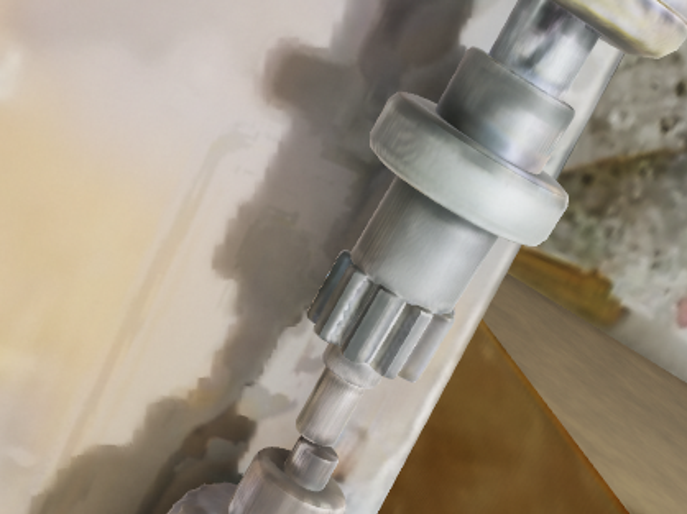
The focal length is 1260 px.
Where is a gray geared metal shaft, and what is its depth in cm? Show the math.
Location: (500, 155)
Edge pixels: (378, 117), (542, 241)
Apparent size = √((542 - 378)² + (241 - 117)²) = 206 px
Physical size ≈ 4.1 cm
Distance from the camera = focal length · physical size / apparent size = 1260 · 4.1 / 206 = 25.1 cm
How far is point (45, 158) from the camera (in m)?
0.261
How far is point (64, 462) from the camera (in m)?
0.294
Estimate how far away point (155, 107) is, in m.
0.263
